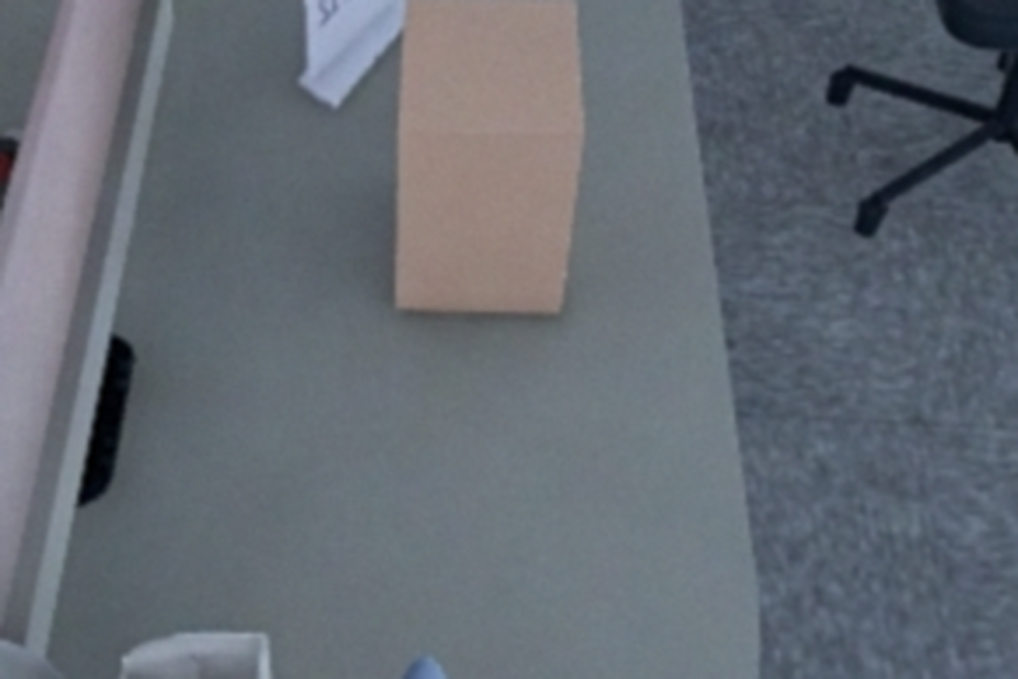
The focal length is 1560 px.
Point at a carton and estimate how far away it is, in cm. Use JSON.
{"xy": [477, 243], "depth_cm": 150.0}
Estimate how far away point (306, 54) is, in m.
1.775
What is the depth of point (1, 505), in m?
1.166
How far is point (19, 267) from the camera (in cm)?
119.5
